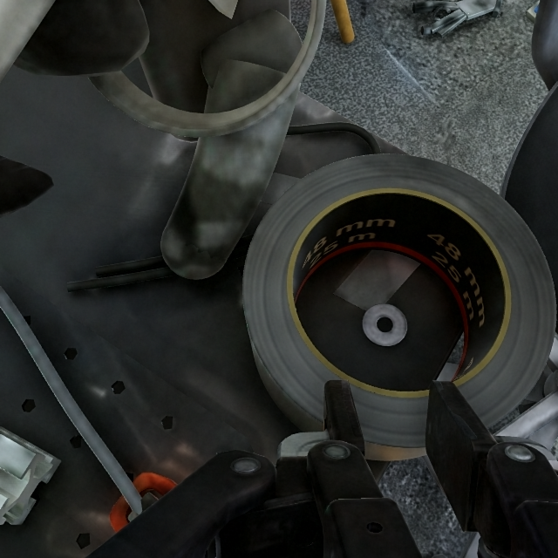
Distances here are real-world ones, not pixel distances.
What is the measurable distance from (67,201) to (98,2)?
0.471 ft

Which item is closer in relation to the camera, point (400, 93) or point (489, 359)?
point (489, 359)

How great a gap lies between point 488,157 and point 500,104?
0.152 metres

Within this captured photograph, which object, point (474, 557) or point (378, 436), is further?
point (474, 557)

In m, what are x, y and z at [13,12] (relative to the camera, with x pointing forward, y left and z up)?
(0.116, 0.052, 0.052)

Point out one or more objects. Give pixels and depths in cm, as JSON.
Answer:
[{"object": "washer", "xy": [375, 334], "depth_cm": 25.5}, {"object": "grey ringed handle", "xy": [233, 125], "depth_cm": 20.6}]

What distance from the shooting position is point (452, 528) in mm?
996

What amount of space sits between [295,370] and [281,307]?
2.3 cm

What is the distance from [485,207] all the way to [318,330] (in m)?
0.086

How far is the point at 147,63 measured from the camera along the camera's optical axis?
0.785 feet

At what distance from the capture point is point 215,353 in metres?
0.256

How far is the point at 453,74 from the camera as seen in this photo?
1380 mm

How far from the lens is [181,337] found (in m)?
0.259

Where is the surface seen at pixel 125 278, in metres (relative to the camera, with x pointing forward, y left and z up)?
(0.264, 0.069, 0.000)

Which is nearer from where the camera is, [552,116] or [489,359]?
[489,359]

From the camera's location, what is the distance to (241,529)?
0.110 metres

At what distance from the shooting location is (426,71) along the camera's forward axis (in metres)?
1.384

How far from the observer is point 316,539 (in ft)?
0.383
